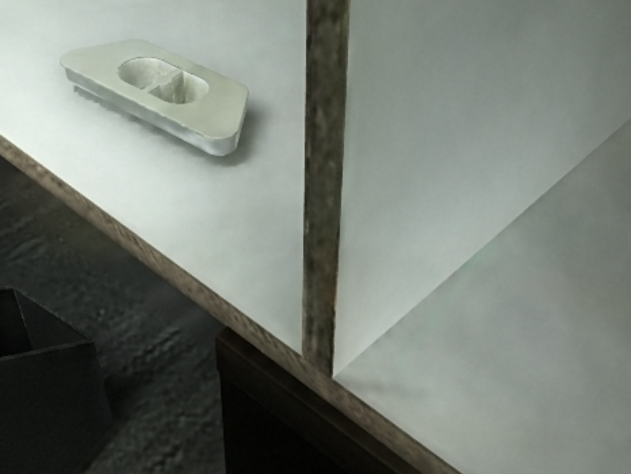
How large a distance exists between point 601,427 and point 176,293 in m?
0.748

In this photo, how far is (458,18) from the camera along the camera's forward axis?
0.808ft

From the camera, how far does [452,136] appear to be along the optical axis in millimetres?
277

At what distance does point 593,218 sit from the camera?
0.351 m

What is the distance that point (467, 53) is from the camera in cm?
26.0

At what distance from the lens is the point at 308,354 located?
29.7 centimetres

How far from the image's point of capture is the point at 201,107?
1.215ft

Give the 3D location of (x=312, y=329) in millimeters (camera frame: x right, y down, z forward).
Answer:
(-1, 27, 287)

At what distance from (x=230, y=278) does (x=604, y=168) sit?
0.509 ft

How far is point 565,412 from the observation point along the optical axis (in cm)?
28.6

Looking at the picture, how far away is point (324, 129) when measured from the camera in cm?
23.5

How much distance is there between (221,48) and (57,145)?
3.79 inches

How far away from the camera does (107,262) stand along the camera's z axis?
1028mm

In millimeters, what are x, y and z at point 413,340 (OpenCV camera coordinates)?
(31, 33, 306)

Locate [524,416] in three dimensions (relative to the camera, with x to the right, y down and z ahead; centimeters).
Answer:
(6.1, 5.2, 28.5)

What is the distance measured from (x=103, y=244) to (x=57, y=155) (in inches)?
27.07

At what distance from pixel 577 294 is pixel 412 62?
12.2cm

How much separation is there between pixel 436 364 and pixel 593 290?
65 millimetres
